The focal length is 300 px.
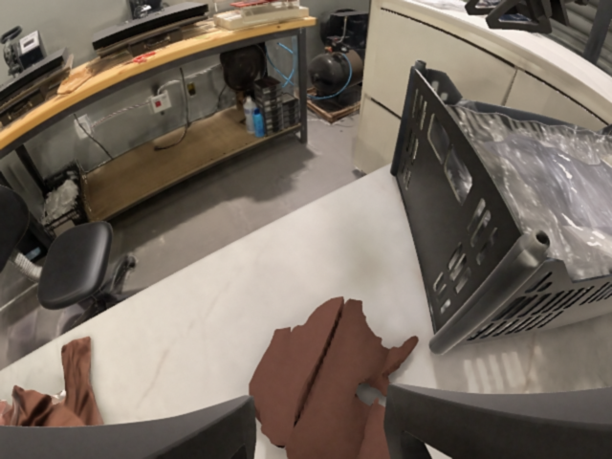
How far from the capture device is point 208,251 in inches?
57.43

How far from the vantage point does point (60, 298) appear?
0.864 meters

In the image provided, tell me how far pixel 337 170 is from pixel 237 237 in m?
0.751

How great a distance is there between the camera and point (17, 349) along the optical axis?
1018 mm

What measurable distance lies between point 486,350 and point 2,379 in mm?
598

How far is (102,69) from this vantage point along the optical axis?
1074 millimetres

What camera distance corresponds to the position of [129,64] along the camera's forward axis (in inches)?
41.23

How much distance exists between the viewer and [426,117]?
0.956 ft

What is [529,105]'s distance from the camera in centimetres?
71.6

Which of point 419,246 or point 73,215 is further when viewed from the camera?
point 73,215

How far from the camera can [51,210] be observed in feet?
4.291

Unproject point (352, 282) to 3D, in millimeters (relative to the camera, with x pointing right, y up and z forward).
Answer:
(51, -58, 325)

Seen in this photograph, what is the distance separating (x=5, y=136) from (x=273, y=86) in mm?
1431

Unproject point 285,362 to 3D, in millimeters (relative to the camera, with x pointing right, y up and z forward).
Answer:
(-16, -107, 225)

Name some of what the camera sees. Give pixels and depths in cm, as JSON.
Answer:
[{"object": "clear plastic bag", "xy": [573, 194], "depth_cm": 25.7}, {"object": "black chair", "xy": [83, 243], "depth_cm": 101.6}]

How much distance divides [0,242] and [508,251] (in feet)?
4.811

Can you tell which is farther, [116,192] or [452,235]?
[116,192]

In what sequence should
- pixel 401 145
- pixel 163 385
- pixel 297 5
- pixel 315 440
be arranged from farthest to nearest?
pixel 297 5 > pixel 401 145 > pixel 163 385 > pixel 315 440
